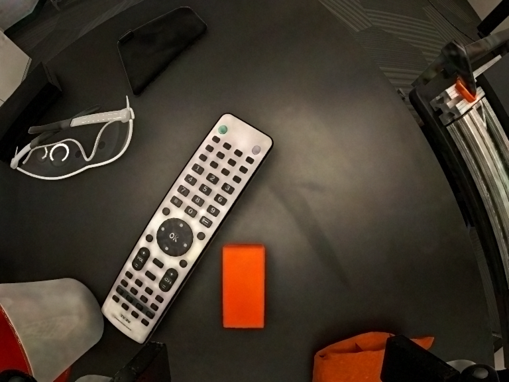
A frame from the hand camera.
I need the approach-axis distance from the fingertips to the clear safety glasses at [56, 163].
10.0 cm from the fingertips.

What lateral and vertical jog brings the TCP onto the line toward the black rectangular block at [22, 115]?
That's 27.8 cm to the left and 16.6 cm up.

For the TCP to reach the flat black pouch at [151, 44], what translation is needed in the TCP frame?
Shift 11.6 cm to the left, 23.3 cm up and 9.5 cm forward.

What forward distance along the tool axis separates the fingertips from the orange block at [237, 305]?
Estimated 7.7 cm.

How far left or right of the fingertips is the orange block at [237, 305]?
Around 2.2 cm to the left.

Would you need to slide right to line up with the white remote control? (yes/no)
no

